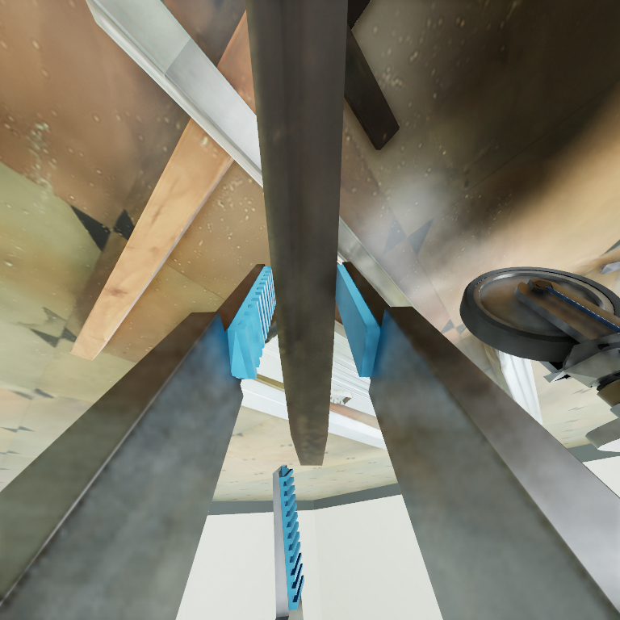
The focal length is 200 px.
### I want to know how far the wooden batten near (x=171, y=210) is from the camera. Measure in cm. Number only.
22.9

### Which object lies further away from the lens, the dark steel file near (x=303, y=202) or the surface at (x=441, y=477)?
dark steel file near (x=303, y=202)

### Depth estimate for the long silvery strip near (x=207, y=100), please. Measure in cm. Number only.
16.4

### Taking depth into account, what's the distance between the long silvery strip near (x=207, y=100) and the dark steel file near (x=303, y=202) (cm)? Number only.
18.6

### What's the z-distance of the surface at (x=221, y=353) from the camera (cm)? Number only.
4.0

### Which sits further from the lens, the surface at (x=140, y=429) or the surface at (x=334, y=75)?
surface at (x=334, y=75)

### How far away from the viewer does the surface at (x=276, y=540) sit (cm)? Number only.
9.6

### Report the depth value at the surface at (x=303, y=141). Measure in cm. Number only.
6.2

